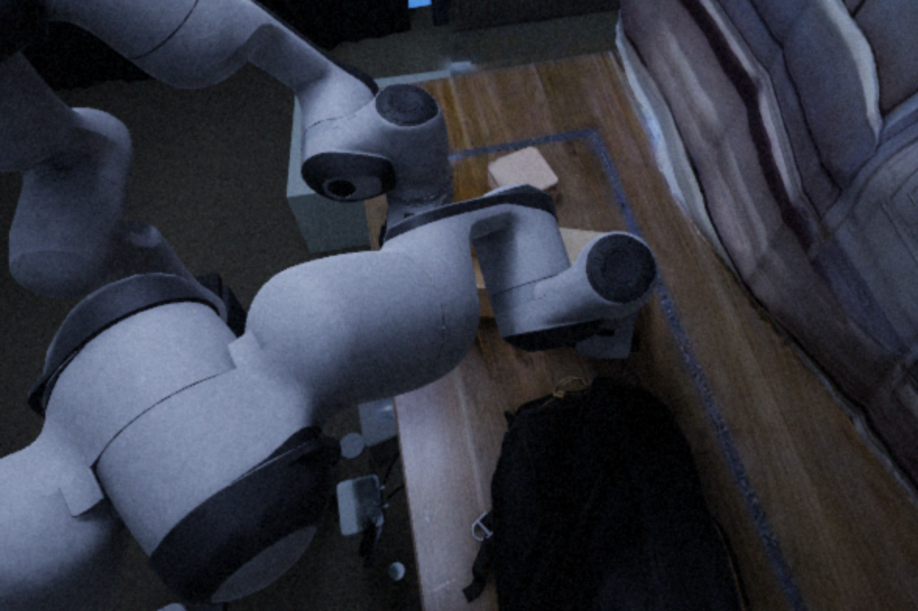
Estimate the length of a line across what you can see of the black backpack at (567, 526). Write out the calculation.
Actual span ≈ 32.6 cm
Edges: (472, 526), (721, 526)
Span in pixels = 721 − 472 = 249 px
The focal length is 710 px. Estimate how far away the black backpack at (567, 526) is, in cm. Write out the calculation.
Depth = focal length × actual span ÷ span in pixels = 710 × 32.6 ÷ 249 = 93.0 cm
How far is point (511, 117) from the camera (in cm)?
140.6
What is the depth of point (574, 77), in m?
1.471
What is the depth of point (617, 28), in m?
1.551
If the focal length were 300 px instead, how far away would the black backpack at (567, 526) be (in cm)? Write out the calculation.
Depth = focal length × actual span ÷ span in pixels = 300 × 32.6 ÷ 249 = 39.3 cm
